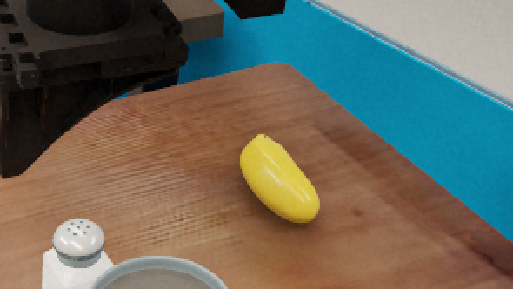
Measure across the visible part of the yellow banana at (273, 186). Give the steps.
True span ≈ 3.2 cm
Edges: (259, 197), (298, 167)
Span in the image = sqrt((298 - 259)^2 + (197 - 167)^2) = 49 px
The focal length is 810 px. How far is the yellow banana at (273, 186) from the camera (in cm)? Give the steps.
Depth = focal length * true span / span in the image = 810 * 3.2 / 49 = 52.9 cm
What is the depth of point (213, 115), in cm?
64.2
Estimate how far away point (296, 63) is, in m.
0.729
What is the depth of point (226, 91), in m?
0.670
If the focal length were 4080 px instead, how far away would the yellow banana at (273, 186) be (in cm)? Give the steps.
Depth = focal length * true span / span in the image = 4080 * 3.2 / 49 = 266.4 cm
